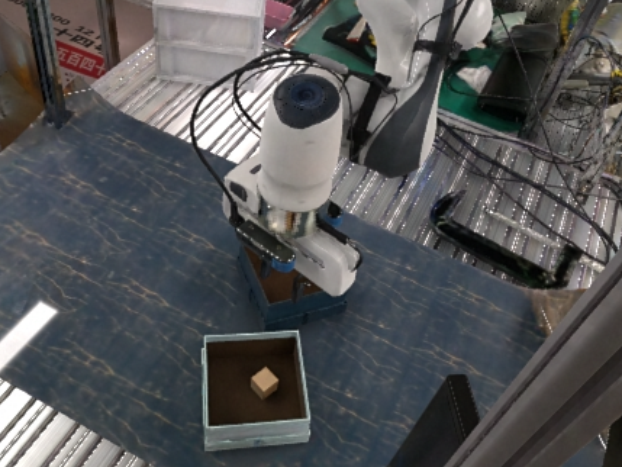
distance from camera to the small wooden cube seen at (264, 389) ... 93.2 cm
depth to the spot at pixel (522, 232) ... 127.6 cm
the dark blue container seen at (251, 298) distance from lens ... 105.2 cm
